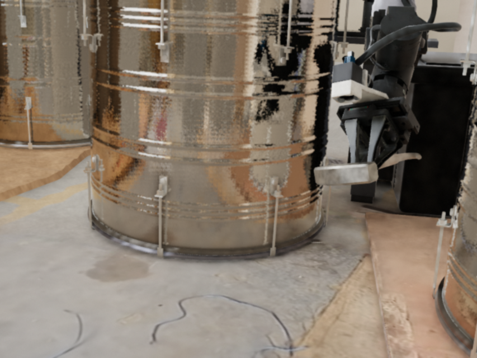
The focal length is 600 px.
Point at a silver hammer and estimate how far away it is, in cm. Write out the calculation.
Position in the image: (332, 174)
Endpoints: (345, 163), (347, 185)
Size in the image = √((347 - 345)² + (185 - 163)²) = 22 px
Actual size ≈ 2.8 cm
Depth = focal length × actual size / size in the image = 600 × 2.8 / 22 = 76.4 cm
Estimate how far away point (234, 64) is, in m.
0.898
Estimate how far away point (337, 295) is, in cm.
88.3
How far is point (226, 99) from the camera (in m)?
0.912
